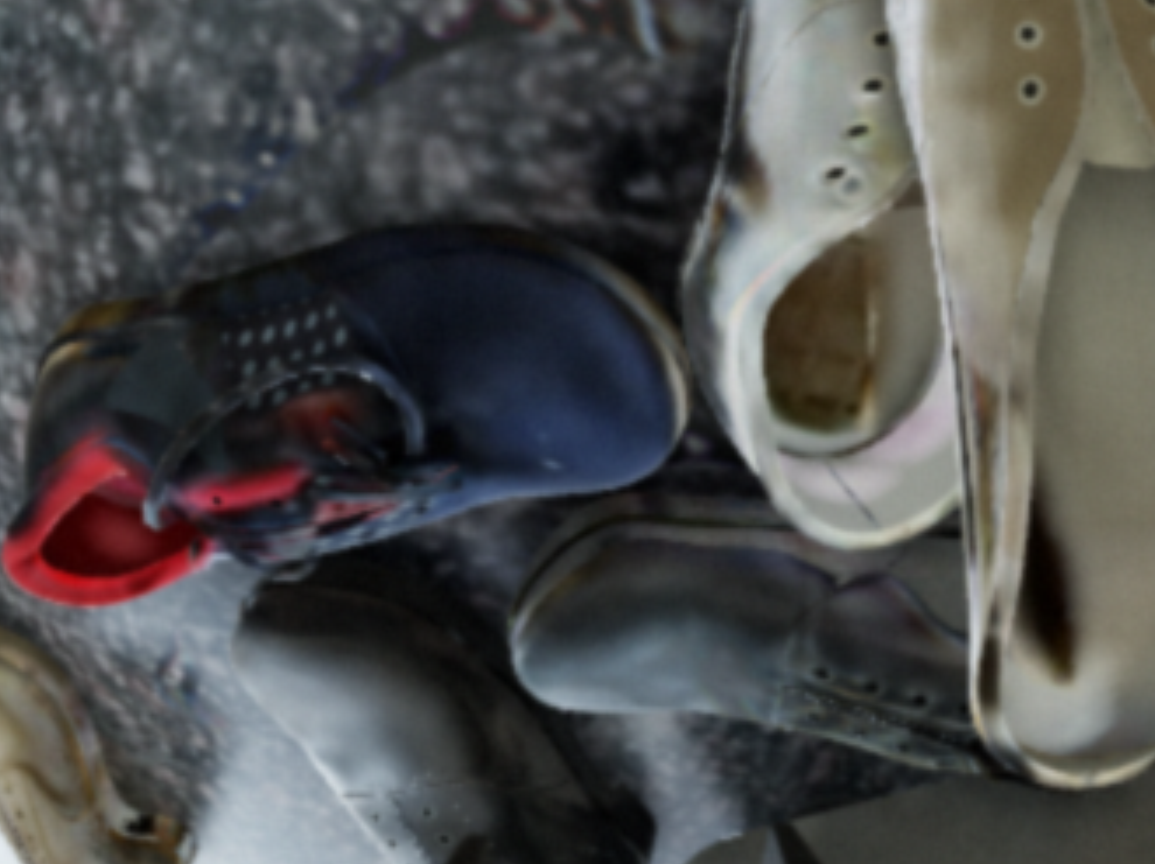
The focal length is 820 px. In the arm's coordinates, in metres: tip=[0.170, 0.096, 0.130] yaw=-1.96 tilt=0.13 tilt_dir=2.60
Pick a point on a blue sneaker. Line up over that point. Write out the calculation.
Blue sneaker: at (484, 330)
Spot straight below the gripper: (641, 425)
Error right in the picture ≈ -0.043 m
Error up in the picture ≈ 0.024 m
Picture right, in the arm's axes = (cos(yaw), sin(yaw)) = (cos(-1.96), sin(-1.96)) = (-0.379, -0.925)
Picture up, in the arm's axes = (-sin(yaw), cos(yaw)) = (0.925, -0.379)
Move = error right * picture right + error up * picture up = -0.043 * (-0.379, -0.925) + 0.024 * (0.925, -0.379) = (0.038, 0.031) m
New position = tip + move = (0.170, 0.096) + (0.038, 0.031) = (0.208, 0.127) m
Length of the move = sqrt(0.038^2 + 0.031^2) = 0.049 m
Lined up before moving (within 0.02 m)? 0.049 >= 0.02, so no
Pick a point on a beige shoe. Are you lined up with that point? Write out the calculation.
Beige shoe: at (1125, 197)
Spot straight below the gripper: (641, 425)
Error right in the picture ≈ 0.106 m
Error up in the picture ≈ 0.080 m
Picture right, in the arm's axes = (cos(yaw), sin(yaw)) = (cos(-1.96), sin(-1.96)) = (-0.379, -0.925)
Picture up, in the arm's axes = (-sin(yaw), cos(yaw)) = (0.925, -0.379)
Move = error right * picture right + error up * picture up = 0.106 * (-0.379, -0.925) + 0.080 * (0.925, -0.379) = (0.034, -0.128) m
New position = tip + move = (0.170, 0.096) + (0.034, -0.128) = (0.204, -0.032) m
Length of the move = sqrt(0.034^2 + (-0.128)^2) = 0.132 m
Lined up (within 0.02 m)? 0.132 >= 0.02, so no
